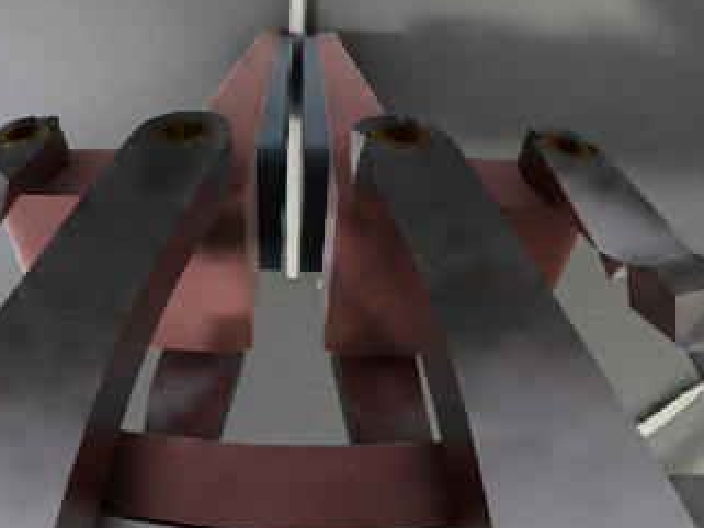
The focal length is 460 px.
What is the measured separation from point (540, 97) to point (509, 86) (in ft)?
0.03

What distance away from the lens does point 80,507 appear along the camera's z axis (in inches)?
0.63

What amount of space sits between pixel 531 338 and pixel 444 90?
0.328ft

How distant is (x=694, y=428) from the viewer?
8.67 inches

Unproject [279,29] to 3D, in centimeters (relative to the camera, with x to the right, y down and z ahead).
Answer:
(-1.6, -5.5, 9.9)

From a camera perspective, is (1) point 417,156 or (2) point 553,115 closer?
(1) point 417,156

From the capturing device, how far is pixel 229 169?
0.04 m

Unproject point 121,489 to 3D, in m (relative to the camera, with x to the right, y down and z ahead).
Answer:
(-0.011, 0.012, 0.020)

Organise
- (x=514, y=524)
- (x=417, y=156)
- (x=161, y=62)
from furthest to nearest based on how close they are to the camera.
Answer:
(x=161, y=62)
(x=417, y=156)
(x=514, y=524)

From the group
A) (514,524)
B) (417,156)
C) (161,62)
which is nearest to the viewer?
(514,524)

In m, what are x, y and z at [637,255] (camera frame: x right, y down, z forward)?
(0.024, 0.000, 0.034)

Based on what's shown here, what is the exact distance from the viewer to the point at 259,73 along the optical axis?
0.07m

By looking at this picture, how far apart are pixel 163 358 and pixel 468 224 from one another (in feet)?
0.13

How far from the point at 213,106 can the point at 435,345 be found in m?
0.05

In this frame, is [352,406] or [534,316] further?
[352,406]

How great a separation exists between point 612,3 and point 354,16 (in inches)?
2.99

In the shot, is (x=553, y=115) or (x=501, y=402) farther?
(x=553, y=115)

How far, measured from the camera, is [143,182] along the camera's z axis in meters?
0.03

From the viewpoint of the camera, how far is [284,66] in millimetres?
76

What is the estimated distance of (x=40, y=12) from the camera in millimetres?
87

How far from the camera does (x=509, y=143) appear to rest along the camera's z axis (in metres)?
0.12

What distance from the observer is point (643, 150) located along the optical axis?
126 mm
